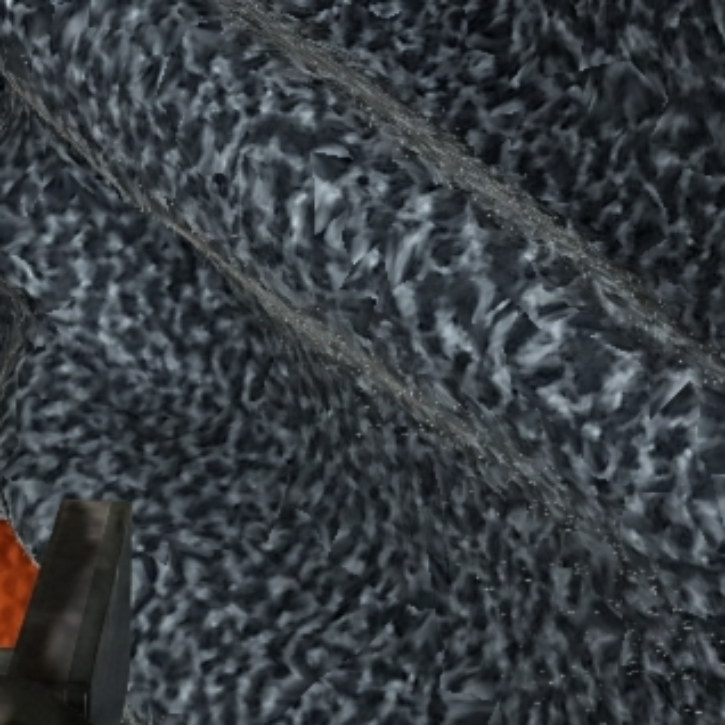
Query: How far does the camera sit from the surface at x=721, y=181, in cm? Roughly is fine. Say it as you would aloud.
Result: forty-four centimetres
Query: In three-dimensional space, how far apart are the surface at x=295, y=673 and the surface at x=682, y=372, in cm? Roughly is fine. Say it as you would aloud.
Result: eighteen centimetres
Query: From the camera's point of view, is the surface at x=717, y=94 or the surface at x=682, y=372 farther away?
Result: the surface at x=717, y=94
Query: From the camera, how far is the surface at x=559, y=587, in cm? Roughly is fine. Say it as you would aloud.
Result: forty-three centimetres
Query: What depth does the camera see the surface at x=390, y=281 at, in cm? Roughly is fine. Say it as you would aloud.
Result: forty centimetres
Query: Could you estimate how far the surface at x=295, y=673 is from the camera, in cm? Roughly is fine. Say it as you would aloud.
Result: forty-eight centimetres
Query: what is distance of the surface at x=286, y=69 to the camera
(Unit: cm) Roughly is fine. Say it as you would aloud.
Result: forty-five centimetres
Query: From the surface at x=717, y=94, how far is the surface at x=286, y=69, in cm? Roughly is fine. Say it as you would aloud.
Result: twelve centimetres
